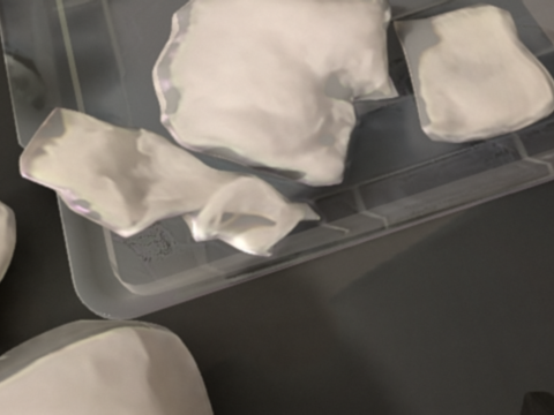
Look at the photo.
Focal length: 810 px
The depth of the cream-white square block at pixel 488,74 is 0.369 meters.
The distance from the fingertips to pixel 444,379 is 0.260 meters.
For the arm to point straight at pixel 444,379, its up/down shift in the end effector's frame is 0.155 meters down.
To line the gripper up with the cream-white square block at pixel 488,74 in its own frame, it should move 0.119 meters right and 0.043 meters down.
